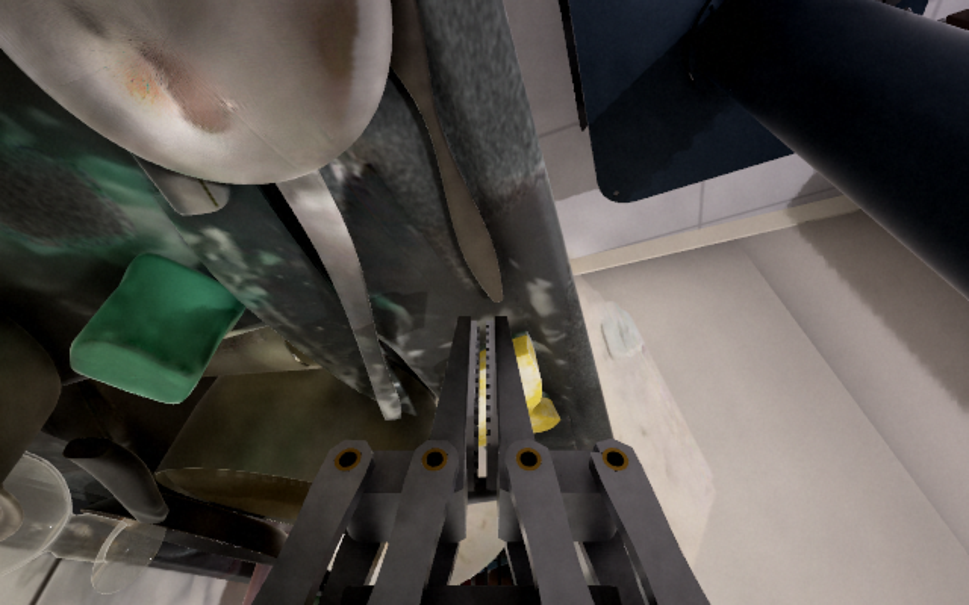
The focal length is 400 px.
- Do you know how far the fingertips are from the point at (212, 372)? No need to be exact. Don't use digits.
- Twenty-one centimetres.
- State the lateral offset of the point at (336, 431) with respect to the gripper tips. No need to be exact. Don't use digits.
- Nine centimetres left.
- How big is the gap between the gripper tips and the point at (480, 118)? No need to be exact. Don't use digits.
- Eight centimetres.
